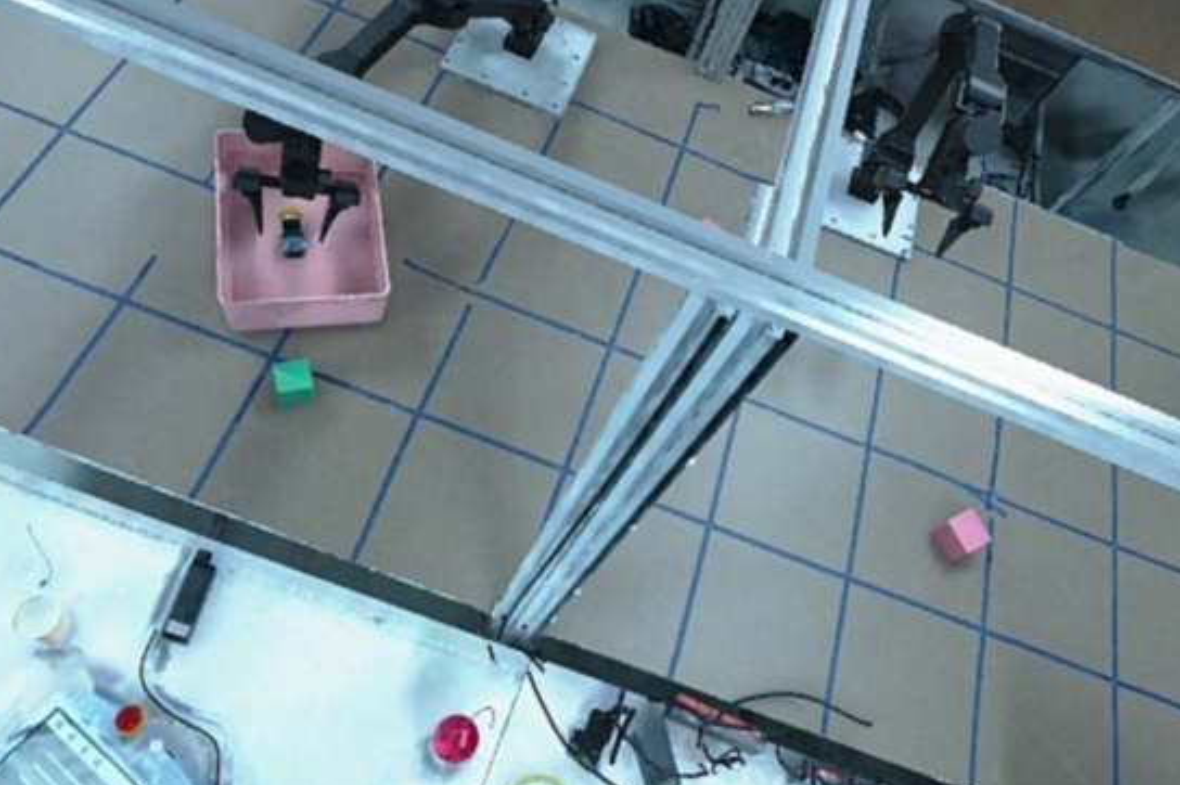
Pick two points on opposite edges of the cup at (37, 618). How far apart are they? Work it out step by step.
True size ≈ 7.4 cm
Edge pixels: (21, 602), (60, 641)
Apparent size = √((60 - 21)² + (641 - 602)²) = 55 px
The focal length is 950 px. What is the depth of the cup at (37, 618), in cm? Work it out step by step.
Distance from the camera = focal length × true size / apparent size = 950 × 7.4 / 55 = 127.8 cm
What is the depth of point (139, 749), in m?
1.189
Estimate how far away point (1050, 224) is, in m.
2.042
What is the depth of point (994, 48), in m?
1.515
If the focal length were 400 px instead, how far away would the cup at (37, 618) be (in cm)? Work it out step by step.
Distance from the camera = focal length × true size / apparent size = 400 × 7.4 / 55 = 53.8 cm
